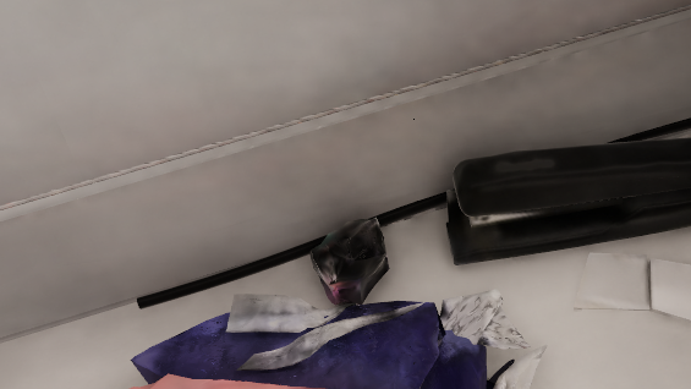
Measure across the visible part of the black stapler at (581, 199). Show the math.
Physical size: about 6.1 cm
Edge pixels: (573, 146), (588, 244)
Size in pixels = sqrt((588 - 573)^2 + (244 - 146)^2) = 99 px
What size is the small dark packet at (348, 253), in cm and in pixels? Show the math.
Physical size: about 4.8 cm
Edge pixels: (339, 228), (365, 299)
Size in pixels = sqrt((365 - 339)^2 + (299 - 228)^2) = 76 px
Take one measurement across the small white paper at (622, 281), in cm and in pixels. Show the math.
Physical size: about 3.7 cm
Edge pixels: (580, 280), (647, 282)
Size in pixels = sqrt((647 - 580)^2 + (282 - 280)^2) = 67 px
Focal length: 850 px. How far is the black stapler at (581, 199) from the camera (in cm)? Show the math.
Depth = focal length * physical size / size in pixels = 850 * 6.1 / 99 = 52.4 cm
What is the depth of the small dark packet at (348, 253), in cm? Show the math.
Depth = focal length * physical size / size in pixels = 850 * 4.8 / 76 = 53.7 cm
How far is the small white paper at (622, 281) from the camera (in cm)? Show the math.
Depth = focal length * physical size / size in pixels = 850 * 3.7 / 67 = 46.9 cm
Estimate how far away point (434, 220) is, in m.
0.57
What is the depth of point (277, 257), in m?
0.56
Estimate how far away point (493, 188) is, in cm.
51.1
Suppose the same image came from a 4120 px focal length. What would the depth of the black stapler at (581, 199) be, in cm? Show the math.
Depth = focal length * physical size / size in pixels = 4120 * 6.1 / 99 = 253.9 cm
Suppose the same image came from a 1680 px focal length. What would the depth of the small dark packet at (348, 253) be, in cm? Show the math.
Depth = focal length * physical size / size in pixels = 1680 * 4.8 / 76 = 106.1 cm
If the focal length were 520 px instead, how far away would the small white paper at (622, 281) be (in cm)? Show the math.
Depth = focal length * physical size / size in pixels = 520 * 3.7 / 67 = 28.7 cm
